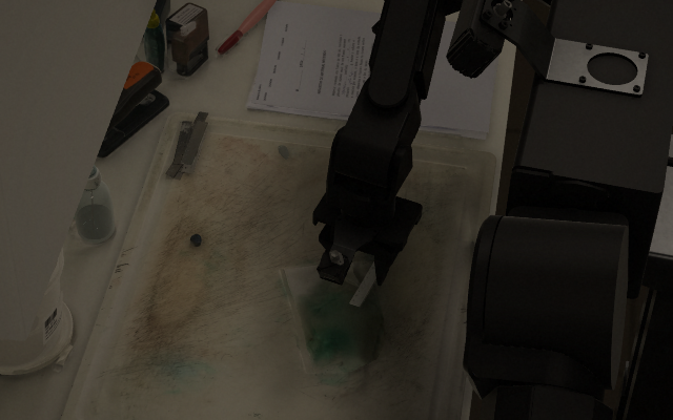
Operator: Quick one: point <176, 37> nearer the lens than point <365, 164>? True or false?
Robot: false
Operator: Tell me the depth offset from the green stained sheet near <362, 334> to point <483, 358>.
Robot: about -62 cm
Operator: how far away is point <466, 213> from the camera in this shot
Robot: about 193 cm
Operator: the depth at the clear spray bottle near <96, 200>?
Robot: about 184 cm
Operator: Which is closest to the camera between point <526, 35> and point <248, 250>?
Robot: point <526, 35>
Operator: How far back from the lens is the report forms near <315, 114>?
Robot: about 205 cm
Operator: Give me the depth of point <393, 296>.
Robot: about 183 cm
